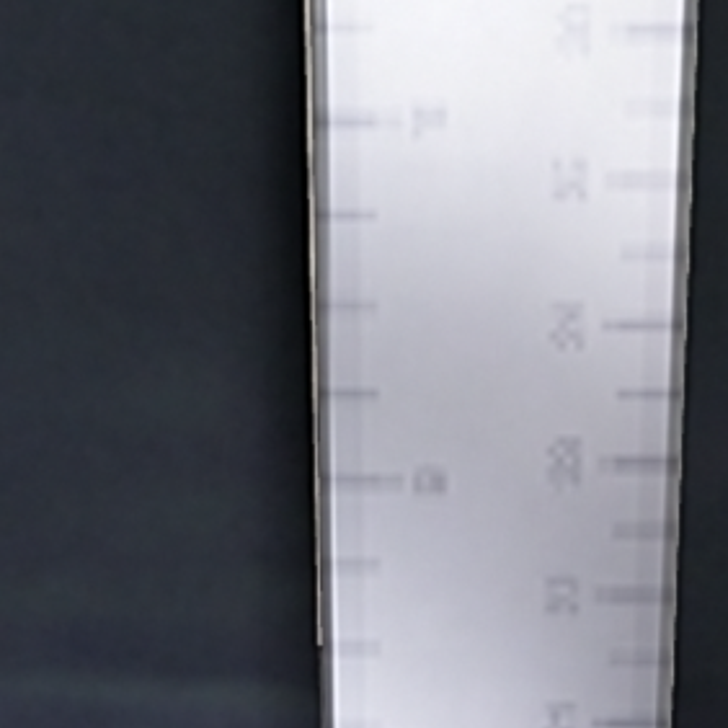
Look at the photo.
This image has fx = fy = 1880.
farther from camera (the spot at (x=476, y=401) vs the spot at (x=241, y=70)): The spot at (x=241, y=70)
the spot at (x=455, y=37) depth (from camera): 128mm
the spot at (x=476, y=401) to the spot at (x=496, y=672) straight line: 21mm
